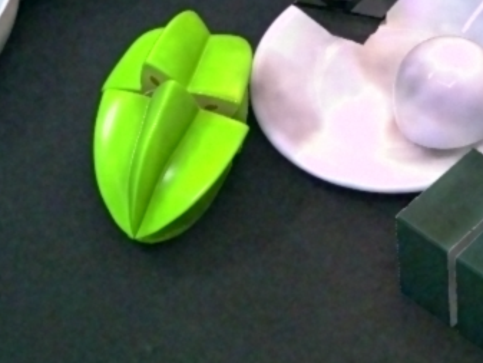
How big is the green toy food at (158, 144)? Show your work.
Actual size ~ 4.6 cm
Edges: (113, 219), (190, 94)
Size in pixels = sqrt((190 - 113)**2 + (219 - 94)**2) = 147 px
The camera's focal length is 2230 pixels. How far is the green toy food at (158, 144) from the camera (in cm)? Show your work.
Depth = focal length * actual size / size in pixels = 2230 * 4.6 / 147 = 69.8 cm
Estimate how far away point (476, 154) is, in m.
0.681
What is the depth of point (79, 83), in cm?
76.3
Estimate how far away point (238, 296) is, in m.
0.700
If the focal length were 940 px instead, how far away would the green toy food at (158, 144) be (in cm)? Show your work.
Depth = focal length * actual size / size in pixels = 940 * 4.6 / 147 = 29.4 cm
